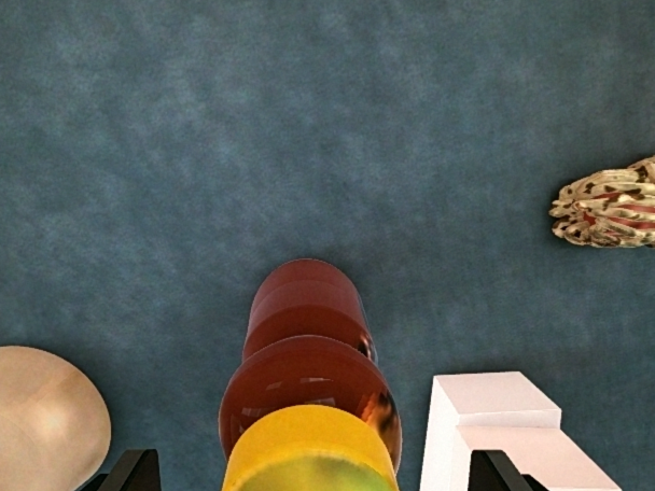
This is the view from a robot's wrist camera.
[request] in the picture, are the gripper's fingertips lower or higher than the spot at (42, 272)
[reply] lower
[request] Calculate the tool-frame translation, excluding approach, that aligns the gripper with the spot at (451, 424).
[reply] right: 0.080m, down: 0.057m
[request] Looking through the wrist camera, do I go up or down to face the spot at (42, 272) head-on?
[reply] up
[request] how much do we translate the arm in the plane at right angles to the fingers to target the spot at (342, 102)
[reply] right: 0.017m, up: 0.125m
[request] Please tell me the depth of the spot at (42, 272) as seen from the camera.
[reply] approximately 0.208m
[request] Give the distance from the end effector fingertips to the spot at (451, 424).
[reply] approximately 0.130m
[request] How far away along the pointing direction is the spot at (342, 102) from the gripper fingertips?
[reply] approximately 0.116m
